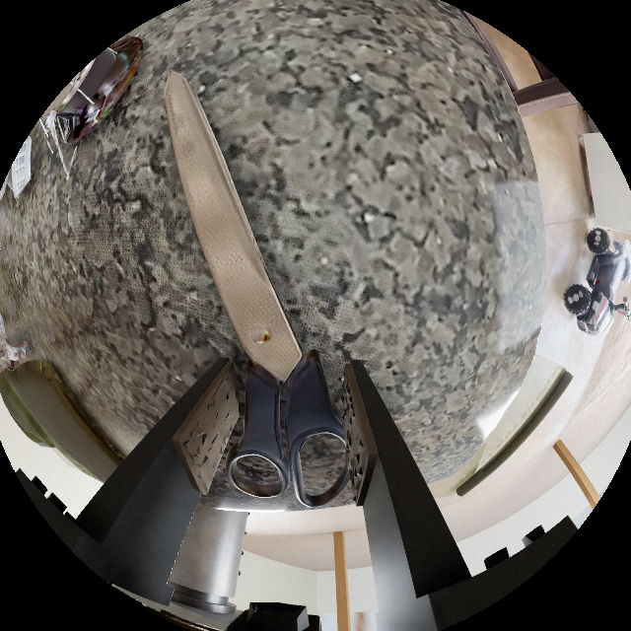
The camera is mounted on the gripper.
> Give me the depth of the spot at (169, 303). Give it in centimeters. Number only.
9
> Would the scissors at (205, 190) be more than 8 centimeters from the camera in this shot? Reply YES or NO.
NO
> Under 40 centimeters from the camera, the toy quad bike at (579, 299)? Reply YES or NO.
NO
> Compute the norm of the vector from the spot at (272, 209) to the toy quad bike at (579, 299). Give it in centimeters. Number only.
168
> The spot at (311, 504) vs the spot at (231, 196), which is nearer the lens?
spot at (231, 196)
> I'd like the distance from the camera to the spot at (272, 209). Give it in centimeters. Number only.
8
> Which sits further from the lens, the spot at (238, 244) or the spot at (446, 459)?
spot at (446, 459)
